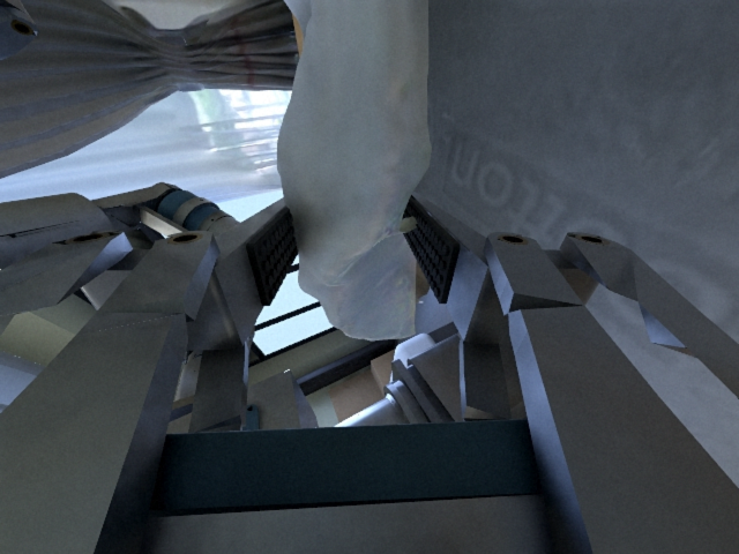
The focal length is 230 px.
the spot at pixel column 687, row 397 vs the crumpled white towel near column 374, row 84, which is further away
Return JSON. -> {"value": "spot at pixel column 687, row 397"}
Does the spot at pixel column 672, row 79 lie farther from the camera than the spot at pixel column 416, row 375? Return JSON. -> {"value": false}
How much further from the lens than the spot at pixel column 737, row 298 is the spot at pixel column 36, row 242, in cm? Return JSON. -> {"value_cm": 9.6}
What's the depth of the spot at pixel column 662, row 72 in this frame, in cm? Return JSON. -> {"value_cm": 13.0}
